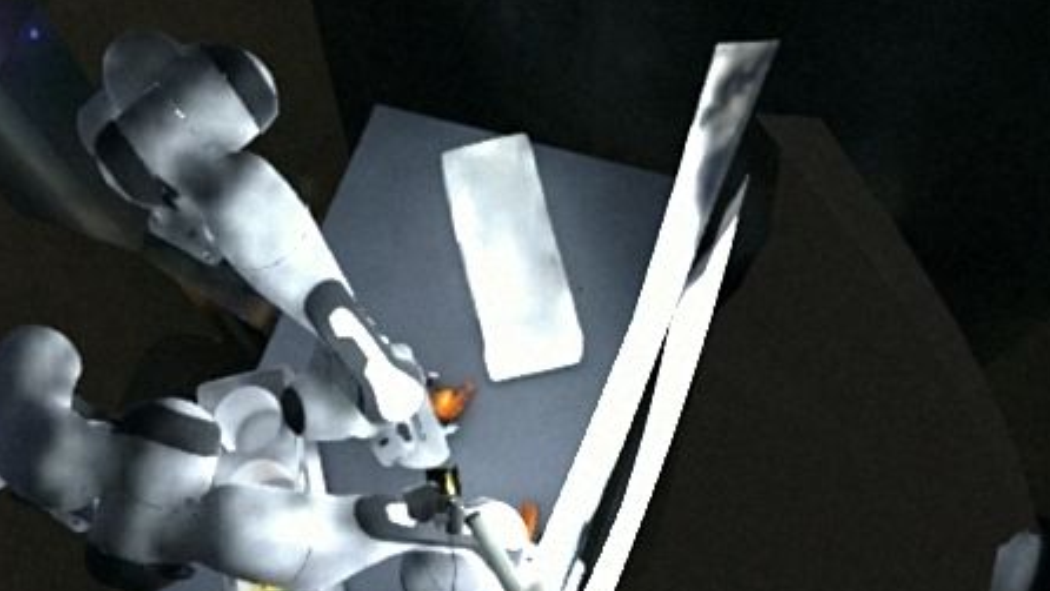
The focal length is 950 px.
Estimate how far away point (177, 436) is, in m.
1.006
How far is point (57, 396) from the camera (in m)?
1.160
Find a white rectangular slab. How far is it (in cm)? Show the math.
Position in the image: (519, 250)
Endpoints: (482, 143), (539, 371)
Size in pixels = sqrt((539 - 482)^2 + (371 - 143)^2) = 235 px
Real size ≈ 40.3 cm
Depth = focal length * real size / size in pixels = 950 * 40.3 / 235 = 162.9 cm
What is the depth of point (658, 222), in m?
1.607
